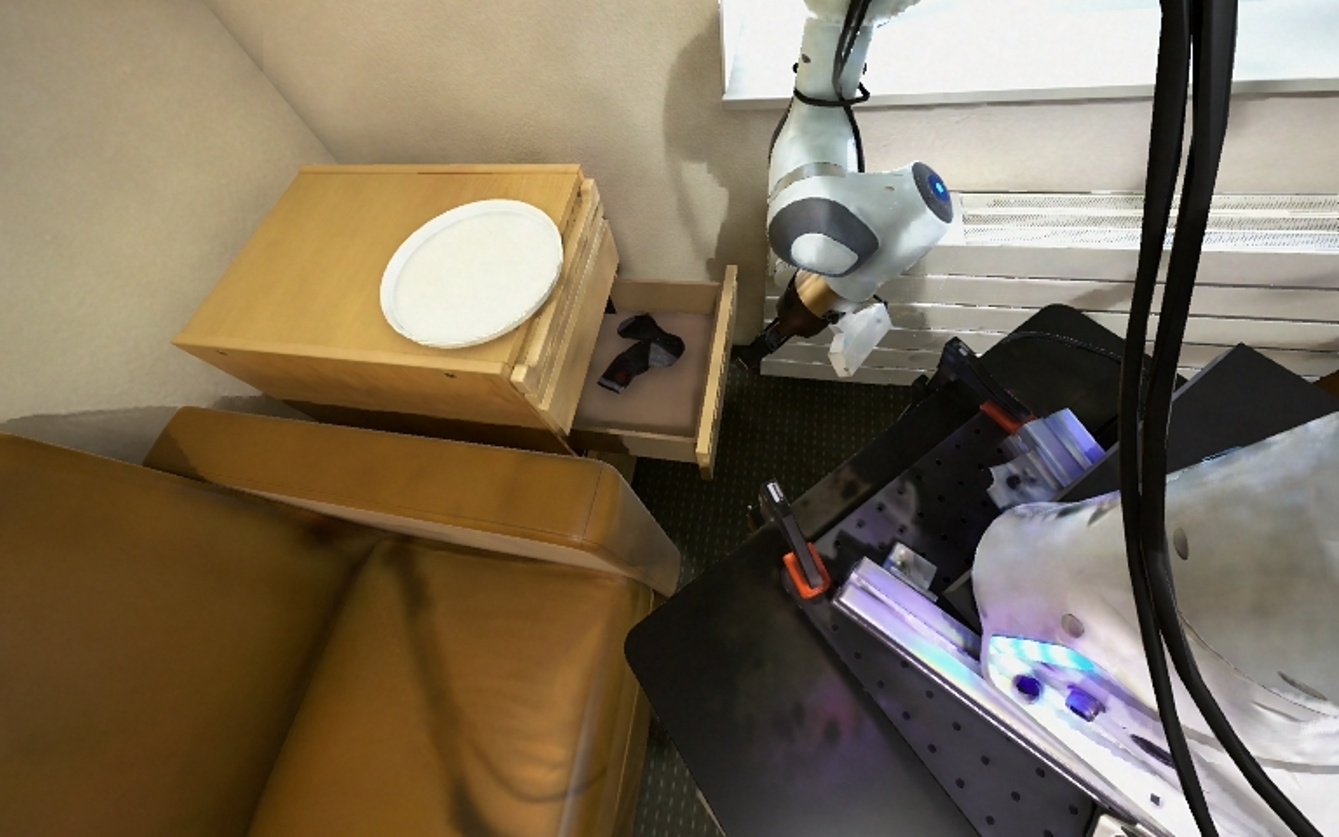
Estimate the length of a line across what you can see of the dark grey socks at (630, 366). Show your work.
Physical span ≈ 16.7 cm
Opposite edges: (613, 390), (660, 326)
Span in the image = √((660 - 613)² + (390 - 326)²) = 79 px
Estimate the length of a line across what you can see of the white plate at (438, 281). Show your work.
Physical span ≈ 26.6 cm
Opposite edges: (385, 317), (557, 231)
Span in the image = √((557 - 385)² + (317 - 231)²) = 192 px
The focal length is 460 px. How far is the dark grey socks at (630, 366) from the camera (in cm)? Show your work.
Depth = focal length × physical span / span in the image = 460 × 16.7 / 79 = 97.2 cm
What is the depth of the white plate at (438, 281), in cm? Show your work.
Depth = focal length × physical span / span in the image = 460 × 26.6 / 192 = 63.7 cm
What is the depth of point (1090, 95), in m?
0.607
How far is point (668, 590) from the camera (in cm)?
97.6
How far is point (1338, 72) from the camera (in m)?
0.549
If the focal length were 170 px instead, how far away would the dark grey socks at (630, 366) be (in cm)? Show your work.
Depth = focal length × physical span / span in the image = 170 × 16.7 / 79 = 35.9 cm
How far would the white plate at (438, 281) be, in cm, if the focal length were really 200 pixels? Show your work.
Depth = focal length × physical span / span in the image = 200 × 26.6 / 192 = 27.7 cm
